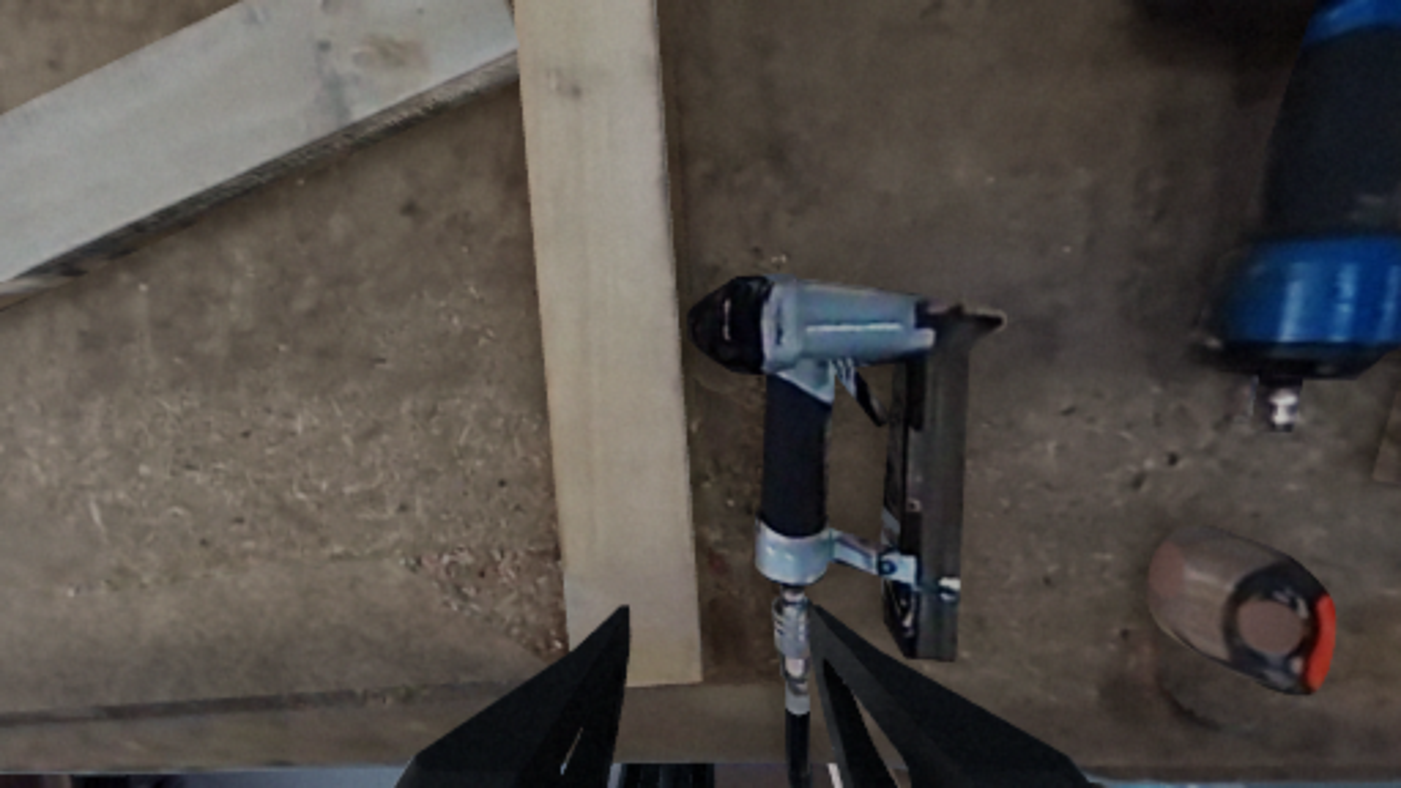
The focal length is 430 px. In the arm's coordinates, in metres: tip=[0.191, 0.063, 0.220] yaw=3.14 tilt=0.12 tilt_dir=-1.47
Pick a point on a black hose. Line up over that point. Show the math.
Black hose: pixel (800, 770)
Spot straight below the gripper: (713, 490)
Error right in the image ≈ 0.052 m
Error up in the image ≈ -0.165 m
Image right, in the arm's axes = (cos(yaw), sin(yaw)) = (cos(3.14), sin(3.14)) = (-1.000, 0.002)
Image up, in the arm's axes = (-sin(yaw), cos(yaw)) = (-0.002, -1.000)
Move = error right * image right + error up * image up = 0.052 * (-1.000, 0.002) + (-0.165) * (-0.002, -1.000) = (-0.052, 0.165) m
Goal = tip + move = (0.191, 0.063) + (-0.052, 0.165) = (0.139, 0.228) m
Length of the move = sqrt((-0.052)^2 + 0.165^2) = 0.173 m
Already lined up (within 0.02 m)? 0.173 >= 0.02, so no
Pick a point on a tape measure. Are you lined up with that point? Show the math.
Tape measure: pixel (1292, 619)
Spot straight below the gripper: (713, 490)
Error right in the image ≈ 0.316 m
Error up in the image ≈ -0.059 m
Image right, in the arm's axes = (cos(yaw), sin(yaw)) = (cos(3.14), sin(3.14)) = (-1.000, 0.002)
Image up, in the arm's axes = (-sin(yaw), cos(yaw)) = (-0.002, -1.000)
Move = error right * image right + error up * image up = 0.316 * (-1.000, 0.002) + (-0.059) * (-0.002, -1.000) = (-0.316, 0.060) m
Goal = tip + move = (0.191, 0.063) + (-0.316, 0.060) = (-0.125, 0.123) m
Length of the move = sqrt((-0.316)^2 + 0.060^2) = 0.322 m
Lined up (within 0.02 m)? 0.322 >= 0.02, so no
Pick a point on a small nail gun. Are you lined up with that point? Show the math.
Small nail gun: pixel (781, 329)
Spot straight below the gripper: (713, 490)
Error right in the image ≈ 0.032 m
Error up in the image ≈ 0.098 m
Image right, in the arm's axes = (cos(yaw), sin(yaw)) = (cos(3.14), sin(3.14)) = (-1.000, 0.002)
Image up, in the arm's axes = (-sin(yaw), cos(yaw)) = (-0.002, -1.000)
Move = error right * image right + error up * image up = 0.032 * (-1.000, 0.002) + 0.098 * (-0.002, -1.000) = (-0.032, -0.098) m
Goal = tip + move = (0.191, 0.063) + (-0.032, -0.098) = (0.159, -0.035) m
Length of the move = sqrt((-0.032)^2 + (-0.098)^2) = 0.103 m
Lined up (within 0.02 m)? 0.103 >= 0.02, so no
